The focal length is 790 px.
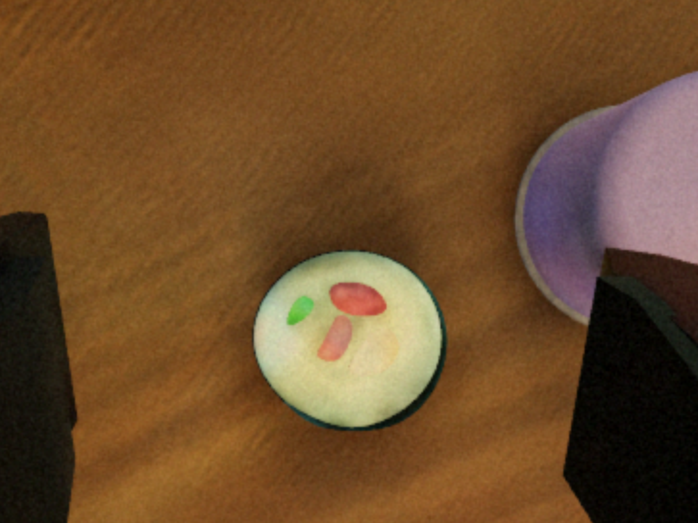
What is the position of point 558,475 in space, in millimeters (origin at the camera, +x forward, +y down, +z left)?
(175, 46, -45)

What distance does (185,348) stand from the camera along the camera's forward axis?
0.171 metres

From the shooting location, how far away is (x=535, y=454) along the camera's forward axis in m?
0.175

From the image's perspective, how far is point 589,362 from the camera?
0.254 ft

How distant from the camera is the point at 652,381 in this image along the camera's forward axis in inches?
2.57

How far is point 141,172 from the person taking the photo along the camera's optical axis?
0.559ft

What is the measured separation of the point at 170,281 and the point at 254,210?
0.95 inches

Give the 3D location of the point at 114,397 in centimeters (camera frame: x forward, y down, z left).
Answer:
(17.0, 2.9, 5.1)

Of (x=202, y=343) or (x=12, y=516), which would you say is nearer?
(x=12, y=516)

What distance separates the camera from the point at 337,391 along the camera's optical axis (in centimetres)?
14.3

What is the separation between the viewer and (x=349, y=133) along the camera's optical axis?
0.568 feet

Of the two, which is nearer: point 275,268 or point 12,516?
point 12,516

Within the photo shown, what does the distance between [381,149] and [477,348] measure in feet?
0.158

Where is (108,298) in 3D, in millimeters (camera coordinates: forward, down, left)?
(170, 8, 53)

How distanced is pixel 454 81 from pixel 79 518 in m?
0.125

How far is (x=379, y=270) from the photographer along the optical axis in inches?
5.64

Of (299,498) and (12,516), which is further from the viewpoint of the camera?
(299,498)

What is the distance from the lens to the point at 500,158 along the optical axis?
0.574 feet

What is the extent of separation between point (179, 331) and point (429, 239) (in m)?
0.058

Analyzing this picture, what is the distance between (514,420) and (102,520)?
0.091 metres
